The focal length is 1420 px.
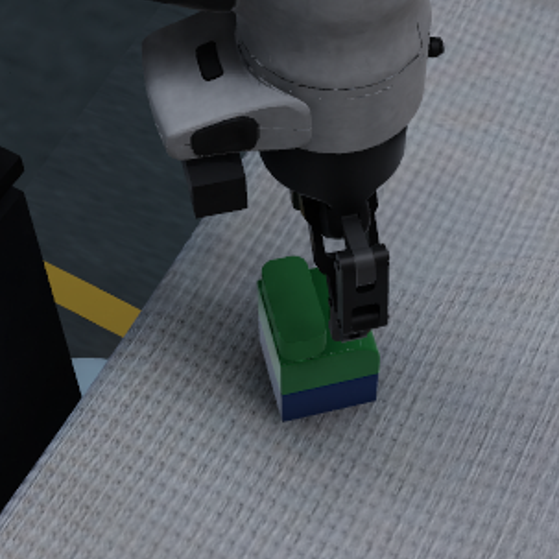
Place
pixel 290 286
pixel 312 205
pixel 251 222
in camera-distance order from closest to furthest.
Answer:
pixel 312 205, pixel 290 286, pixel 251 222

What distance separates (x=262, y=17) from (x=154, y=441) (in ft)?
1.220

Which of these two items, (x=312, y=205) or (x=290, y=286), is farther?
(x=290, y=286)

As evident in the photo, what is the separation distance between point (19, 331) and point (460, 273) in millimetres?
352

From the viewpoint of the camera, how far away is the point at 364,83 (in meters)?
0.617

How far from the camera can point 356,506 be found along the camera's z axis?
877 millimetres

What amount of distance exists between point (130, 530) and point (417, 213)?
0.987 feet

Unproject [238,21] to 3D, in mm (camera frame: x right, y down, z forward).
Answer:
(-18, -114, 632)

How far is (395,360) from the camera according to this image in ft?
3.056

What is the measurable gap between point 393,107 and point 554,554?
0.347m

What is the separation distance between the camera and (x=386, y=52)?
61.0 cm

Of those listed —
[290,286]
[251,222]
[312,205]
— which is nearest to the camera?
[312,205]

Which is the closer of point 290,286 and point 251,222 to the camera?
point 290,286

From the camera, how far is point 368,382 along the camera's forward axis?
0.891 metres

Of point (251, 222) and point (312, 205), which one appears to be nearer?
point (312, 205)

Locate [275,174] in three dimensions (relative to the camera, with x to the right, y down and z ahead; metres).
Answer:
(-0.002, -0.052, 0.701)

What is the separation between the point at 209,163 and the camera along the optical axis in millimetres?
656

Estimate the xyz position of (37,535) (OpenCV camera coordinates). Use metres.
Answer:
(-0.145, 0.155, 0.867)

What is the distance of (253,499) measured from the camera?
0.881m

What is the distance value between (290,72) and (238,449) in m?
0.345

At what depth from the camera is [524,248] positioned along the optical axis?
97.8cm

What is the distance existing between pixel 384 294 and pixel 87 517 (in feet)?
0.883

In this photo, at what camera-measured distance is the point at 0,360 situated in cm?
109.5
